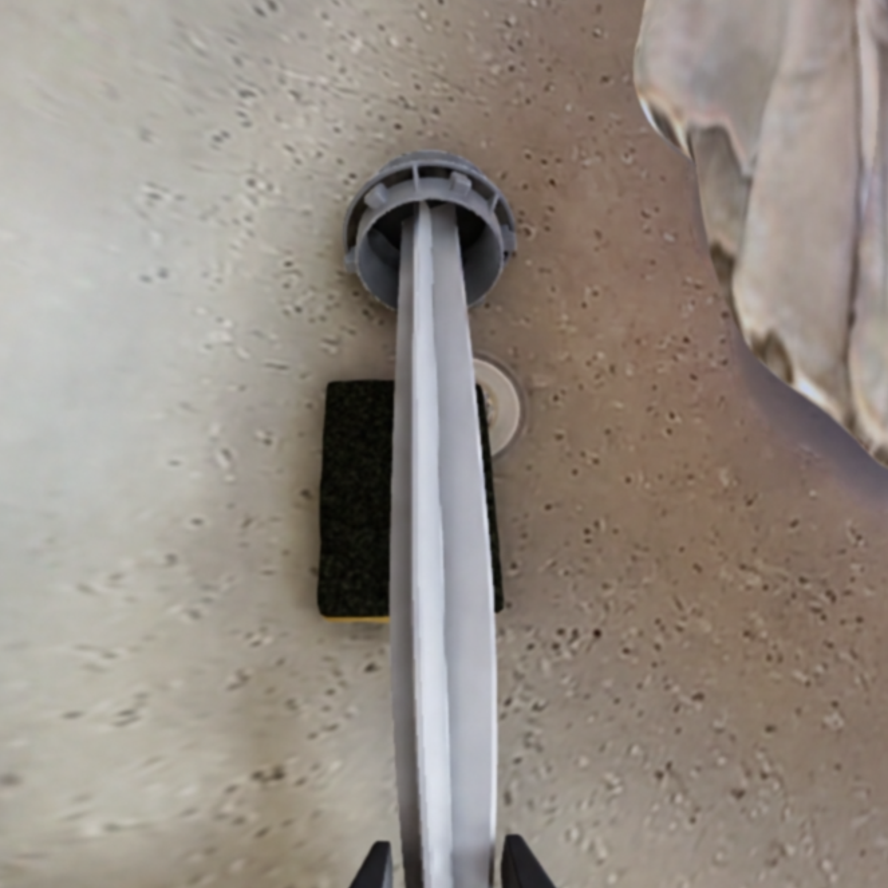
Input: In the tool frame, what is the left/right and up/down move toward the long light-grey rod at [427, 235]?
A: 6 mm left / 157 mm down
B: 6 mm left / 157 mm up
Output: B: 6 mm left / 157 mm up
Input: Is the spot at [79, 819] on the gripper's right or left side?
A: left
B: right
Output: A: left
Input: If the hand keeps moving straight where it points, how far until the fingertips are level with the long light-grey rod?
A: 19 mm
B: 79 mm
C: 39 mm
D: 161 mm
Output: D: 161 mm
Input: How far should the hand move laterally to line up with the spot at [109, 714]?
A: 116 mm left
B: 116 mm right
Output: A: 116 mm left
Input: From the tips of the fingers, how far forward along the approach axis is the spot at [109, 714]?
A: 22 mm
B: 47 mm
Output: B: 47 mm
